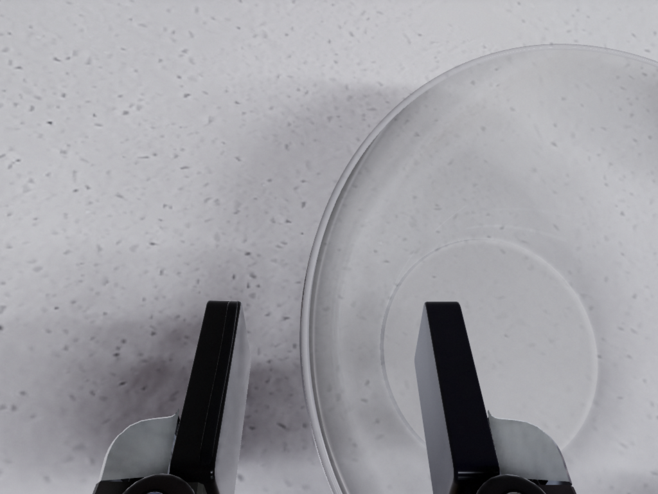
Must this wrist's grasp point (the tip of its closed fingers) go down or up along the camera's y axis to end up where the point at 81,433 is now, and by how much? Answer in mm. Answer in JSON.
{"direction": "down", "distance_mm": 55}

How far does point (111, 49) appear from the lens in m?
0.247

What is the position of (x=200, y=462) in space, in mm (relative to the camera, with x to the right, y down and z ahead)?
(-20, 34, 84)

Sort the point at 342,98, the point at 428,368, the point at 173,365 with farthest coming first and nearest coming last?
the point at 342,98 → the point at 173,365 → the point at 428,368

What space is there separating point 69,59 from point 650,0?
1.043ft

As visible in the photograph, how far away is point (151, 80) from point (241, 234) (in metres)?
0.083

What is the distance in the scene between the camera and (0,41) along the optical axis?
239 millimetres

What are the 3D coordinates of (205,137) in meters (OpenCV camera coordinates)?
(-0.056, -0.050, 0.246)

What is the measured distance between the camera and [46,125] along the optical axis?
0.768 feet

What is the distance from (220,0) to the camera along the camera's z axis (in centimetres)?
26.3

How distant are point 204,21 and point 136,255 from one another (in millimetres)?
118

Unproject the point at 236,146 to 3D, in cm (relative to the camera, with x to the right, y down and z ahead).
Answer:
(-4.2, -4.6, 24.7)

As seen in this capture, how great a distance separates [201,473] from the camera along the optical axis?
0.084 meters

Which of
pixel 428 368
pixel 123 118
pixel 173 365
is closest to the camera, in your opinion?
pixel 428 368

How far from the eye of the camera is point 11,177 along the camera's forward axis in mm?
226

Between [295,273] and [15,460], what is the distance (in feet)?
0.424

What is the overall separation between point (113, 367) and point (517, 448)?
0.571ft

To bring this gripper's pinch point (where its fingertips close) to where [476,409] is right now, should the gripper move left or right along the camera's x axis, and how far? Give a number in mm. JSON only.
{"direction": "right", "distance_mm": 24}

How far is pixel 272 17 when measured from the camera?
0.266 m

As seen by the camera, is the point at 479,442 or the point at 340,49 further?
the point at 340,49

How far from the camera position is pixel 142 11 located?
25.5cm

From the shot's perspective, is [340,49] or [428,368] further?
[340,49]

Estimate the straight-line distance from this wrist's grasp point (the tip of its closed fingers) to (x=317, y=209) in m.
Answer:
0.133

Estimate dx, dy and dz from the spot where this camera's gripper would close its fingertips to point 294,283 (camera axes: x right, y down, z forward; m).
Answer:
(-0.016, -0.001, 0.118)

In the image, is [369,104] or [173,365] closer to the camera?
[173,365]

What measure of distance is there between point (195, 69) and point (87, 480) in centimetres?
18.1

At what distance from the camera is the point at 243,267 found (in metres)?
0.235
